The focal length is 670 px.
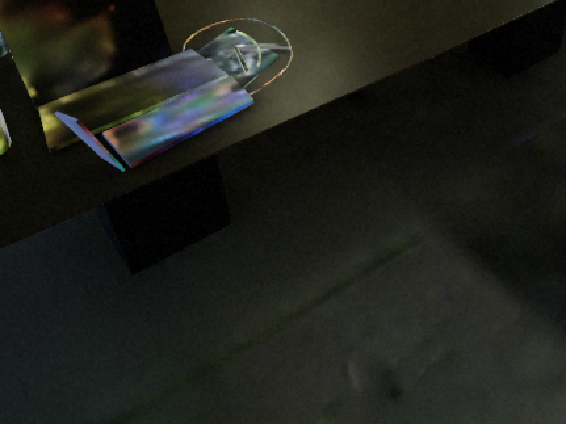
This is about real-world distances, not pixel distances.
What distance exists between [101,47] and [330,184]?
961 millimetres

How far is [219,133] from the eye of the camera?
1.235 m

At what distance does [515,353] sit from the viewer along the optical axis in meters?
1.681

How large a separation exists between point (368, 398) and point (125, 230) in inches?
29.38

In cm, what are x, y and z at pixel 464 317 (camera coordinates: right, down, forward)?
(47.8, 27.7, 176.6)

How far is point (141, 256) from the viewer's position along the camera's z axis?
194.3cm

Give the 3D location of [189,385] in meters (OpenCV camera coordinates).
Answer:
(-0.209, 0.406, 1.742)

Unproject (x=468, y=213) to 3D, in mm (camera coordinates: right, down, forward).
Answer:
(558, 6, 1991)

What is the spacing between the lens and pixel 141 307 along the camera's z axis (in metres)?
1.904

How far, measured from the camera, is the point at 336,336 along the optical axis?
5.828 ft

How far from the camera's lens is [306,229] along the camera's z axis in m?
2.017

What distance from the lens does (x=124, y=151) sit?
3.967 ft

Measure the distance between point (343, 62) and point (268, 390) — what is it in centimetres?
82.2

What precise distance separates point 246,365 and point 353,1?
92.0 cm

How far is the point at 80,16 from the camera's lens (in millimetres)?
1289

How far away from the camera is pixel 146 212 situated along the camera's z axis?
72.68 inches

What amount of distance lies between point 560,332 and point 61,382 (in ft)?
4.043

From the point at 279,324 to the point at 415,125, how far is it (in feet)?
2.836
